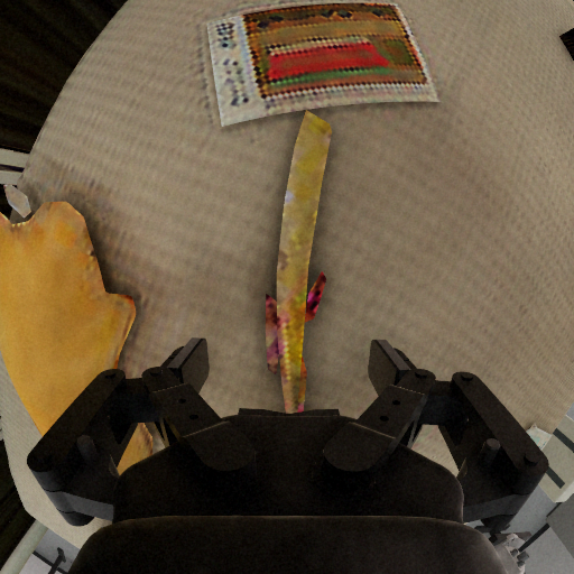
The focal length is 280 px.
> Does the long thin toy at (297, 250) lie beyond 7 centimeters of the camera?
Yes.
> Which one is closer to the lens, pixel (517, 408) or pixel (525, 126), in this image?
Pixel (525, 126).
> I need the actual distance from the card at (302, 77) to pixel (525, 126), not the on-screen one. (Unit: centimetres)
Approximately 17.7 centimeters.
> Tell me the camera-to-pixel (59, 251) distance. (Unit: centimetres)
Approximately 12.8 centimeters.
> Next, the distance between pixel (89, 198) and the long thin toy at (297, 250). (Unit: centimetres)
Approximately 14.3 centimeters.
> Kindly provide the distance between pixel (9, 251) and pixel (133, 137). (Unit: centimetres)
Approximately 11.3 centimeters.
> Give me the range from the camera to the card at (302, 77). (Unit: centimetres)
Approximately 13.6 centimeters.
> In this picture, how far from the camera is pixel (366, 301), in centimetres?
Approximately 16.4 centimeters.
